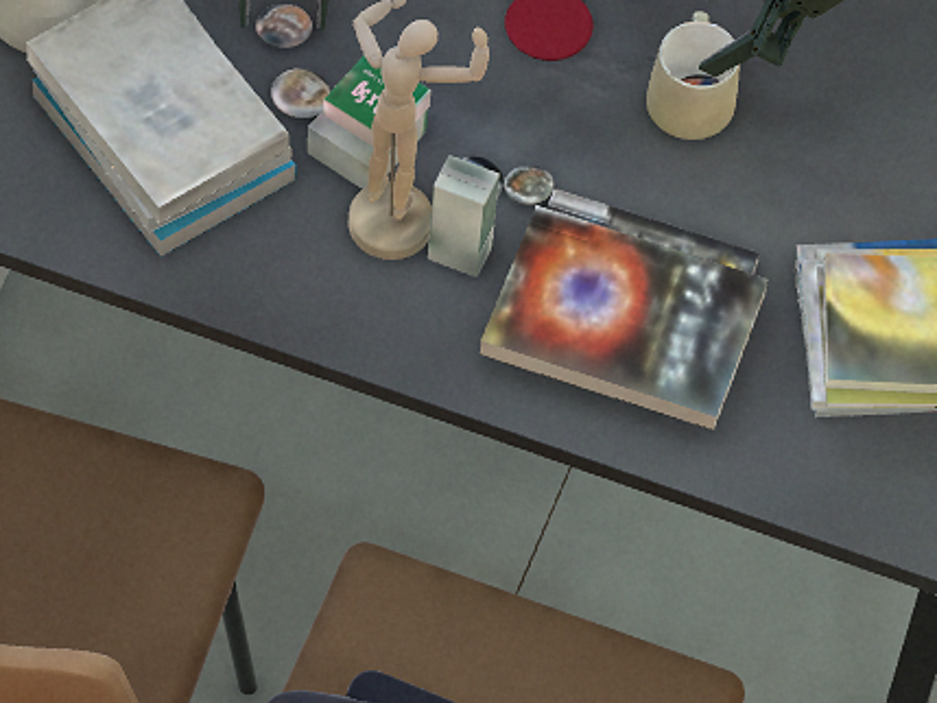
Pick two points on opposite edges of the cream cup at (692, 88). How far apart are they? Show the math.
True size ~ 11.4 cm
Edges: (681, 137), (709, 24)
Apparent size = sqrt((709 - 681)**2 + (137 - 24)**2) = 116 px
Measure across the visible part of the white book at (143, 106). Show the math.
True size ~ 15.7 cm
Edges: (96, 145), (217, 48)
Apparent size = sqrt((217 - 96)**2 + (145 - 48)**2) = 155 px
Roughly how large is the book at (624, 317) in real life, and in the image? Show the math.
True size ~ 23.8 cm
Edges: (506, 279), (742, 355)
Apparent size = sqrt((742 - 506)**2 + (355 - 279)**2) = 248 px
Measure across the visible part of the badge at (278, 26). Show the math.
True size ~ 5.7 cm
Edges: (255, 26), (311, 26)
Apparent size = 311 - 255 = 56 px
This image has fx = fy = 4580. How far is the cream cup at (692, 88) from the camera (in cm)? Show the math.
Distance = focal length * true size / apparent size = 4580 * 11.4 / 116 = 450.1 cm
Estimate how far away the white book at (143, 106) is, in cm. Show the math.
Distance = focal length * true size / apparent size = 4580 * 15.7 / 155 = 463.9 cm
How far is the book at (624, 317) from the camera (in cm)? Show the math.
Distance = focal length * true size / apparent size = 4580 * 23.8 / 248 = 439.5 cm
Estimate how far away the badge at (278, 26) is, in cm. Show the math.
Distance = focal length * true size / apparent size = 4580 * 5.7 / 56 = 466.2 cm
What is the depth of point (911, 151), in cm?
455.4
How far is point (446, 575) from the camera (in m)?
4.618
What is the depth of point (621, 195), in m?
4.526
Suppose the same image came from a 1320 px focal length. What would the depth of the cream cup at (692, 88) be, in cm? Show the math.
Distance = focal length * true size / apparent size = 1320 * 11.4 / 116 = 129.7 cm
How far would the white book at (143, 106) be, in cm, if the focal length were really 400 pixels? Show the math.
Distance = focal length * true size / apparent size = 400 * 15.7 / 155 = 40.5 cm
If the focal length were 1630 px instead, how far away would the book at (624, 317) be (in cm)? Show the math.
Distance = focal length * true size / apparent size = 1630 * 23.8 / 248 = 156.4 cm
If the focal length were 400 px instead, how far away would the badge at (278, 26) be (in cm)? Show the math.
Distance = focal length * true size / apparent size = 400 * 5.7 / 56 = 40.7 cm
